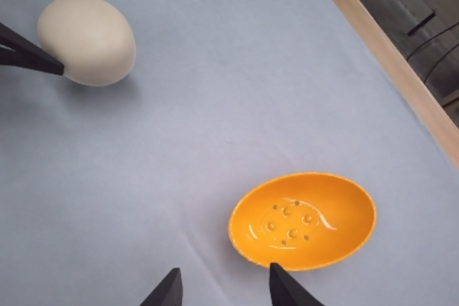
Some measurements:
| the orange bowl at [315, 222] sideways correction (cm; use signs: + is left) | -8.8 |
| pixel [181, 119] left or right of hand | left |
| pixel [145, 216] horizontal side vs hand | left |
| required lateral move for pixel [246, 42] | right |
